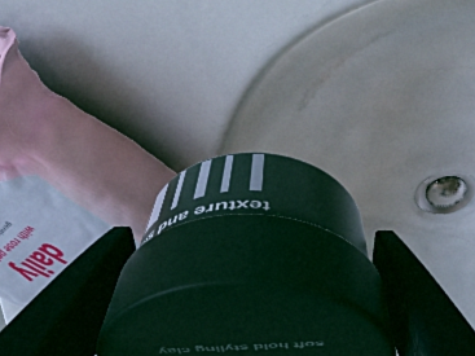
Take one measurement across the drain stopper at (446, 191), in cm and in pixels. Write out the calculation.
True size ≈ 3.5 cm
Edges: (425, 191), (465, 191)
Size in pixels = 465 - 425 = 40 px
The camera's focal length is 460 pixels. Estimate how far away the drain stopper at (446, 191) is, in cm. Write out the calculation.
Distance from the camera = focal length × true size / size in pixels = 460 × 3.5 / 40 = 40.2 cm
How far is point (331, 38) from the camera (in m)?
0.233
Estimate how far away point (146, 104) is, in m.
0.193
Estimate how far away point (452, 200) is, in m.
0.409
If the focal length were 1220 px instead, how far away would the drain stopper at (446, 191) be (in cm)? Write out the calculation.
Distance from the camera = focal length × true size / size in pixels = 1220 × 3.5 / 40 = 106.8 cm
